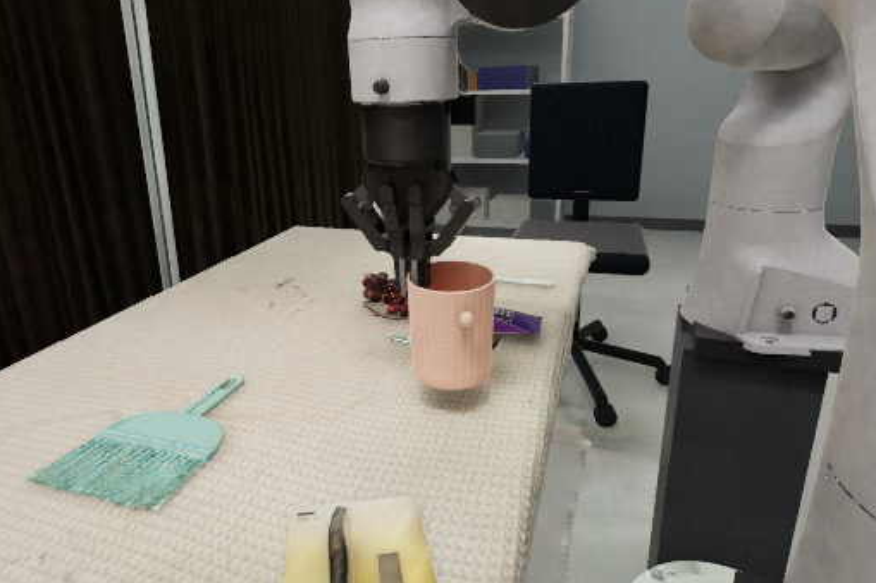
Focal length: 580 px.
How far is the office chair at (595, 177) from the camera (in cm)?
214.2
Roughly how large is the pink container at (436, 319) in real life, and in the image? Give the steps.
Physical size: about 12.1 cm
Edges: (451, 261), (451, 389)
Size in the image = 389 - 261 = 128 px
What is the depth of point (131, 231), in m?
1.059
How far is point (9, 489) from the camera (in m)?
0.451
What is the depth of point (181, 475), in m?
0.453
